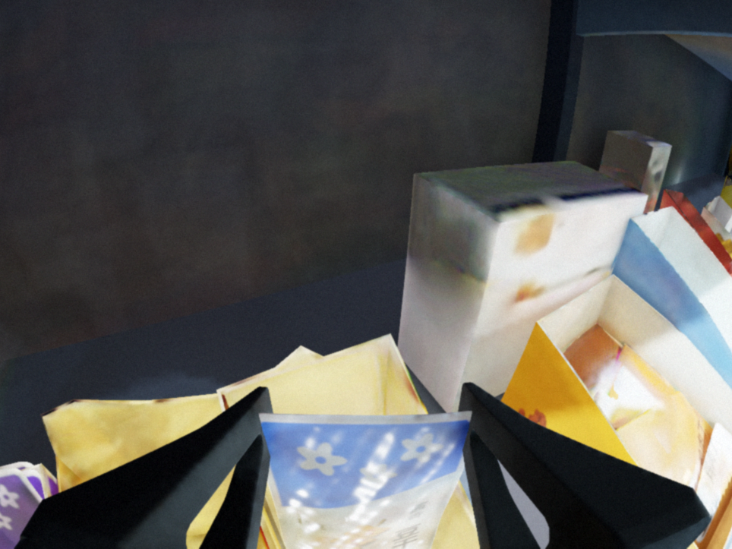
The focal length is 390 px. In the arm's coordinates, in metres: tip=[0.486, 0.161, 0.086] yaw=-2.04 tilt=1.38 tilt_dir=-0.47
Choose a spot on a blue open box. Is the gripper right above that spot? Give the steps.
Blue open box: at (688, 269)
Spot straight below the gripper: (358, 539)
Offset right in the picture ≈ 0.284 m
Offset up in the picture ≈ 0.142 m
Picture right, in the arm's axes = (cos(yaw), sin(yaw)) = (cos(-2.04), sin(-2.04)) = (-0.452, -0.892)
Picture up, in the arm's axes = (-sin(yaw), cos(yaw)) = (0.892, -0.452)
Move = offset right × picture right + offset up × picture up = 0.284 × (-0.452, -0.892) + 0.142 × (0.892, -0.452) = (-0.002, -0.318) m
Target = tip + move = (0.486, 0.161) + (-0.002, -0.318) = (0.484, -0.157) m
Distance to move = √((-0.002)² + (-0.318)²) = 0.318 m
Lined up (within 0.02 m)? 0.318 ≥ 0.02, so no
